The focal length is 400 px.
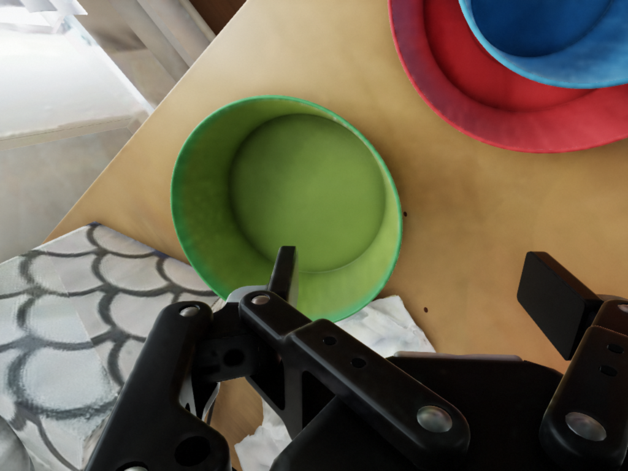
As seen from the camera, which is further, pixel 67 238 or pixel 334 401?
pixel 67 238

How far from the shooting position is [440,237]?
0.22 meters

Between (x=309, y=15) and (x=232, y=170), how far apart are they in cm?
9.5

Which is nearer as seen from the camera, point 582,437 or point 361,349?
point 582,437

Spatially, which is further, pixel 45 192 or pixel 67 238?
pixel 45 192

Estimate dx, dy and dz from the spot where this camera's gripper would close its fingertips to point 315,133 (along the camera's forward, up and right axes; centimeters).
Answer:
(5.1, 6.5, -3.7)

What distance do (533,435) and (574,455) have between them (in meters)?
0.01

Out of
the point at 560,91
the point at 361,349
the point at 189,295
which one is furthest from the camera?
the point at 189,295

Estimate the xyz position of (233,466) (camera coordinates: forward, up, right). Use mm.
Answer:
(353, -204, -71)

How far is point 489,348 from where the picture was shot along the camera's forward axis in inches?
9.47

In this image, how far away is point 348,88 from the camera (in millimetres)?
207

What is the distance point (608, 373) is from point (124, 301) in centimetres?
22.8

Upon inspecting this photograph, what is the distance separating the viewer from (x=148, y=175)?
0.26 m

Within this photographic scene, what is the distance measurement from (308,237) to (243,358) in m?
0.14

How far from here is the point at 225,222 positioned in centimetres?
24.8

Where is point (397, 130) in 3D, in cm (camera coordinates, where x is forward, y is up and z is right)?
(20.8, 5.5, 4.4)

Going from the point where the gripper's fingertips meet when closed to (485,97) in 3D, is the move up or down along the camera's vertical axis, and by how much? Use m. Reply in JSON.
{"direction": "up", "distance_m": 0.075}

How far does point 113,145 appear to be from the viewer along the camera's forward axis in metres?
0.55

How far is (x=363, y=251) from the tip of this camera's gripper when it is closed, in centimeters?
7.0

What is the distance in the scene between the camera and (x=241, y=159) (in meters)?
0.24

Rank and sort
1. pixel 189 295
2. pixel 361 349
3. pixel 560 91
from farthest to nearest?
1. pixel 189 295
2. pixel 560 91
3. pixel 361 349

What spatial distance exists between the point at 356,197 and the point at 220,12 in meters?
0.90

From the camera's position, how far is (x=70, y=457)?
169 millimetres

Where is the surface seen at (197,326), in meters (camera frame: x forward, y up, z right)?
(0.100, -0.023, -0.029)

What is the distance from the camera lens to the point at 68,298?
0.22 metres

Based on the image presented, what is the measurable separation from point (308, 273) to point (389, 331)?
0.06 meters

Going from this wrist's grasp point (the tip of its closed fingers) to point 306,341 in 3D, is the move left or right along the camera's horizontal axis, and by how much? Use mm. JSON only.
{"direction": "left", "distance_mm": 39}
